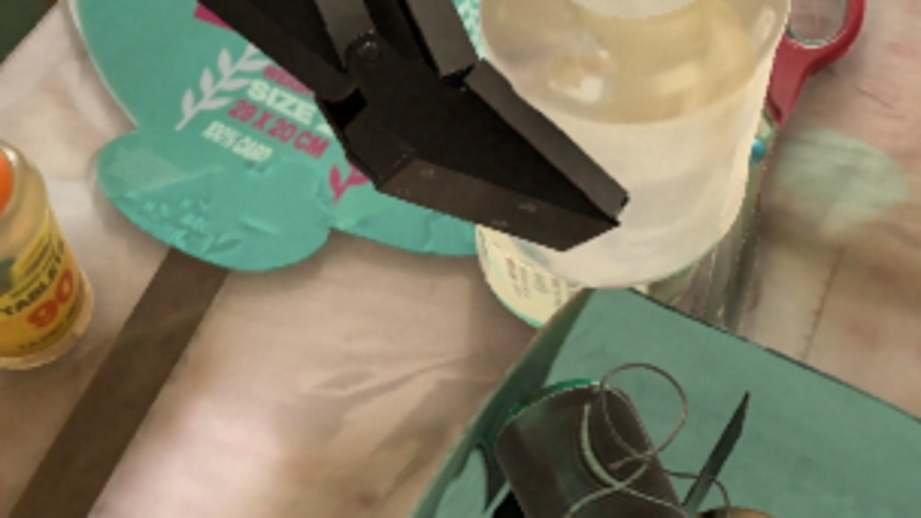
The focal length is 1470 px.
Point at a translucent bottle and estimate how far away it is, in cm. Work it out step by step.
Location: (586, 4)
Edge pixels: (479, 12), (769, 83)
Size in the image = sqrt((769 - 479)^2 + (83 - 12)^2) = 299 px
Real size: about 5.5 cm
Distance from the camera = focal length * real size / size in the image = 1470 * 5.5 / 299 = 27.0 cm
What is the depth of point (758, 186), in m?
0.588
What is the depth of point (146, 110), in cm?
61.9
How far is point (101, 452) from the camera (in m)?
0.553
